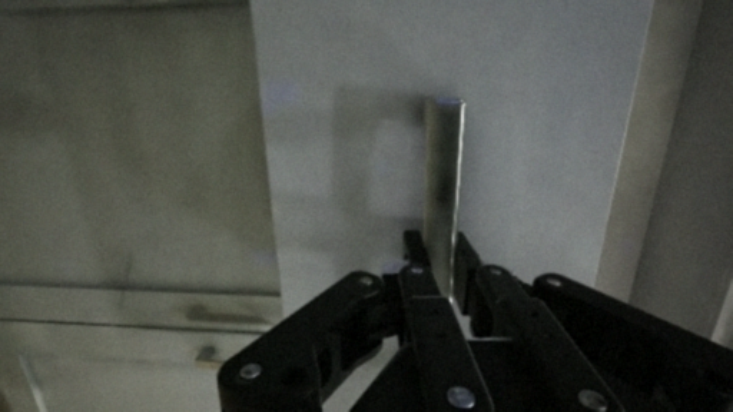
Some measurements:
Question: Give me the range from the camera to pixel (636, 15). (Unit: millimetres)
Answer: 141 millimeters.

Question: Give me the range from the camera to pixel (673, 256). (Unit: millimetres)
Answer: 930 millimeters.

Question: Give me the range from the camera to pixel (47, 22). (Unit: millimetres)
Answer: 403 millimeters.

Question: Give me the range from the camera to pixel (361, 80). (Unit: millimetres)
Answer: 159 millimeters.

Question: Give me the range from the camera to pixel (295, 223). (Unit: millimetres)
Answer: 184 millimeters.

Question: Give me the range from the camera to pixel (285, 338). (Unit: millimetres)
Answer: 91 millimeters.

